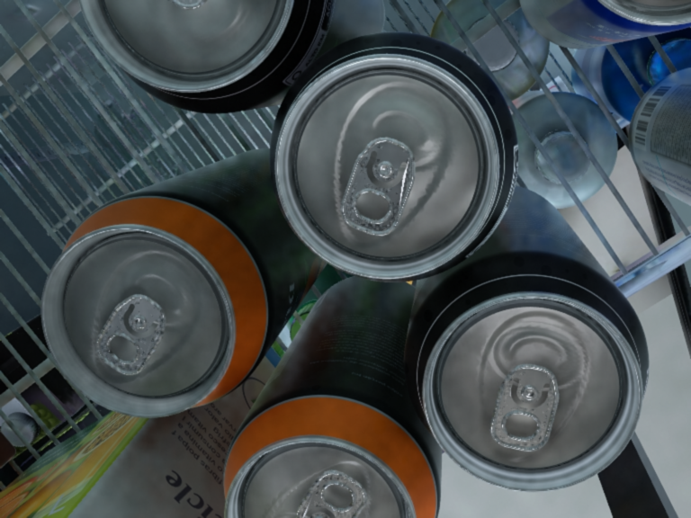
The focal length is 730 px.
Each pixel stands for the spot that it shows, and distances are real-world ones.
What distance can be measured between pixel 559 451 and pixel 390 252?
0.224ft

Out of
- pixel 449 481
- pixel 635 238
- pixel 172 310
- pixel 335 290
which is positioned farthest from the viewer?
pixel 449 481

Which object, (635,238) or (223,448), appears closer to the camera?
(223,448)

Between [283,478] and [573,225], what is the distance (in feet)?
4.356

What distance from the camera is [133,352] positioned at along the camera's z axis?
200 mm

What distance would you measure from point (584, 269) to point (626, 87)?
0.998ft

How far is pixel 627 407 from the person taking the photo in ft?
0.605

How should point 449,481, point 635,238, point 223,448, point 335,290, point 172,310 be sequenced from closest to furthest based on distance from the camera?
point 172,310, point 223,448, point 335,290, point 635,238, point 449,481

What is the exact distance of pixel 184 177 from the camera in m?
0.232

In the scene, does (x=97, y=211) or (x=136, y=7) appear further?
(x=97, y=211)

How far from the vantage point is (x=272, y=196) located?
0.247 metres

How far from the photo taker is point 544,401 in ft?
0.611

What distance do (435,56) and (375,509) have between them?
0.121m

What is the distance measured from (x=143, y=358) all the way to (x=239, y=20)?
0.304 ft

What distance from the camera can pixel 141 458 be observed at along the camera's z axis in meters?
0.230

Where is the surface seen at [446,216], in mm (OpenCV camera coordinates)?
(25, -10, 179)

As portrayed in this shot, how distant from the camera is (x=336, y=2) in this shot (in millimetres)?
190

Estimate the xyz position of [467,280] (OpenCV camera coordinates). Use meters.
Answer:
(0.032, 0.006, 0.192)

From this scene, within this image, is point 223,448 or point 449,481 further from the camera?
point 449,481

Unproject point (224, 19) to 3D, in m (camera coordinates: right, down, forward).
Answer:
(-0.029, -0.058, 0.175)

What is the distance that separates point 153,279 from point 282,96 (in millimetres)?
62

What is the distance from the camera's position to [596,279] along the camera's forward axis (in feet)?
0.620

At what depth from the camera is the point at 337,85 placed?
0.583ft
